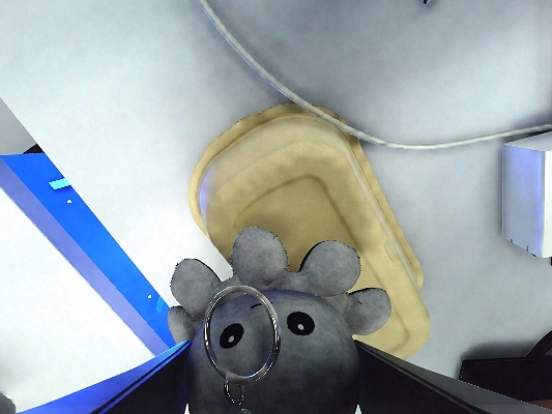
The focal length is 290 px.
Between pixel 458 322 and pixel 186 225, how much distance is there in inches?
8.73

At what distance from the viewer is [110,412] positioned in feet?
0.16

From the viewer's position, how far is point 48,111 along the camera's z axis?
166 millimetres

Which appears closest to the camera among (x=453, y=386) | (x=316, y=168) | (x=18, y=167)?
(x=453, y=386)

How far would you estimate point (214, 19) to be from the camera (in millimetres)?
140

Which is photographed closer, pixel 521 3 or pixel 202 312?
pixel 202 312

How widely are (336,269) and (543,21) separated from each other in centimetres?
18.6

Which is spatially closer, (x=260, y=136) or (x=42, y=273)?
(x=260, y=136)

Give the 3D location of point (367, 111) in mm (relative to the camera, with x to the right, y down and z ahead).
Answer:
(54, -57, 180)

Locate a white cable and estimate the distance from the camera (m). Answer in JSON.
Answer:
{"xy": [221, 27], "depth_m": 0.140}

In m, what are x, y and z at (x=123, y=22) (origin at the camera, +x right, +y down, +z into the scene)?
(-0.082, -0.100, 0.154)

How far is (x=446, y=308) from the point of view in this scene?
23.5cm

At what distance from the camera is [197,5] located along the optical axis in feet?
0.51

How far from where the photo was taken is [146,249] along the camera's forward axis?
0.20 meters

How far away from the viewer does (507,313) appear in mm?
240

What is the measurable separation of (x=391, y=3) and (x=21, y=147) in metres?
1.10

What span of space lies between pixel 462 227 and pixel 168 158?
20.3cm

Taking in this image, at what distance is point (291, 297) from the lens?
3.86 inches
